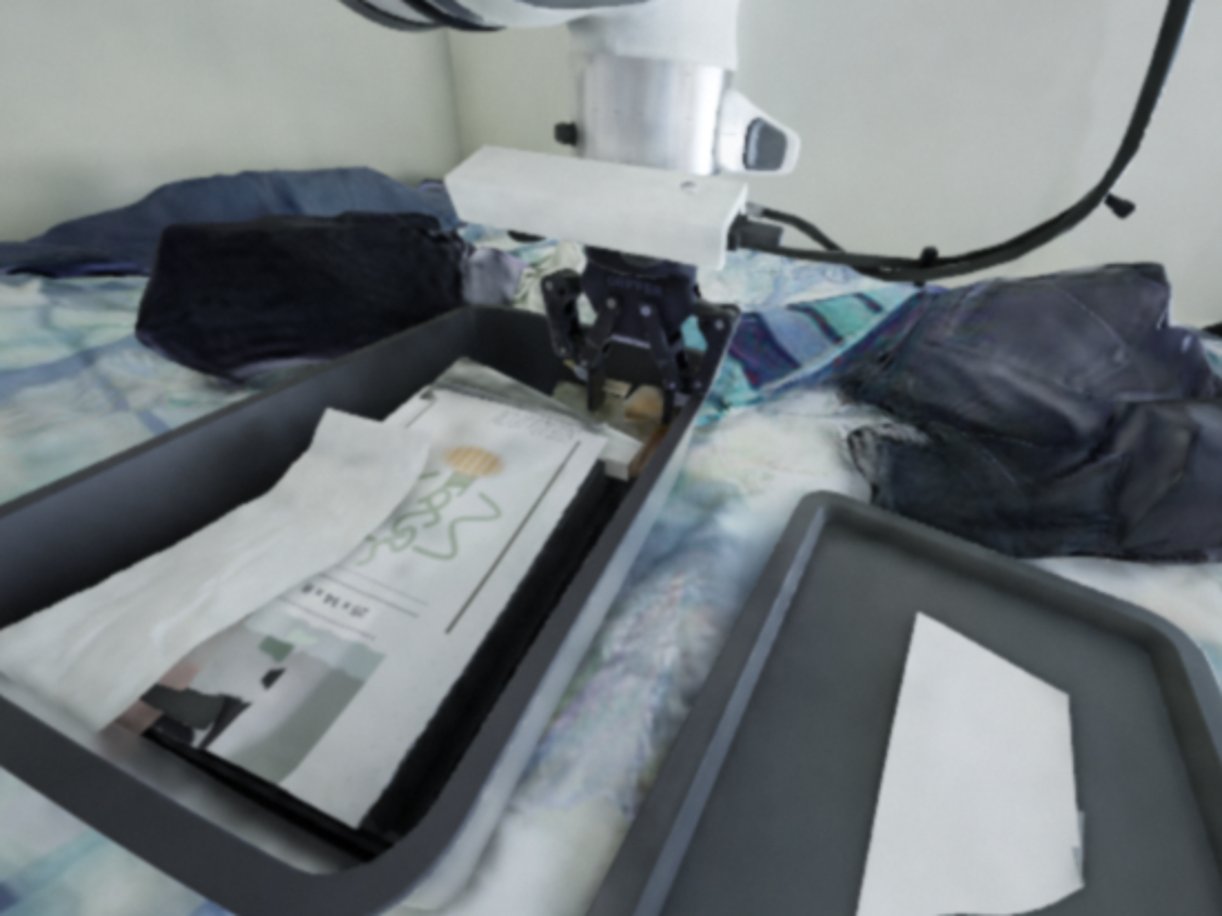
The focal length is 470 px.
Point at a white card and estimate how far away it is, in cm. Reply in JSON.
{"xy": [970, 792], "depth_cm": 22.2}
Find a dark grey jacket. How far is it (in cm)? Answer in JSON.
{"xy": [1054, 344], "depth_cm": 43.8}
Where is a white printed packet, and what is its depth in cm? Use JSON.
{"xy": [415, 595], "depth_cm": 21.9}
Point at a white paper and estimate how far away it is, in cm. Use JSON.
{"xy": [176, 586], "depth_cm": 19.7}
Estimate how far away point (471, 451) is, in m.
0.293
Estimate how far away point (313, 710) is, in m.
0.179
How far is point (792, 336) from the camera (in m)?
0.551
